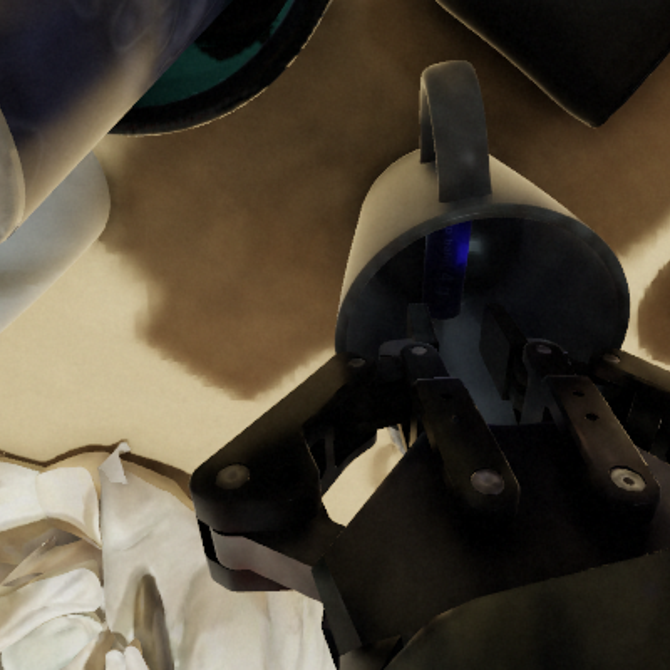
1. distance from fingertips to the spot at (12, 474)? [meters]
I estimate 0.286 meters.
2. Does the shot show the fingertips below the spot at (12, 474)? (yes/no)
No.
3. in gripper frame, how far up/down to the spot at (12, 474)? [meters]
It's 0.120 meters down.
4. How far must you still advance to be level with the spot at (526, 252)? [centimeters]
Something like 2.7 centimeters.
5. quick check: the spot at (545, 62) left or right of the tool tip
Right, I think.
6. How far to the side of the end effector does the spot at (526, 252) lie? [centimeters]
It's 3.7 centimeters to the right.
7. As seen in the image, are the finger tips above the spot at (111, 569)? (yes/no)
Yes.
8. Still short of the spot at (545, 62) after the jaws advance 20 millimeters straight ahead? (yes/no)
No.
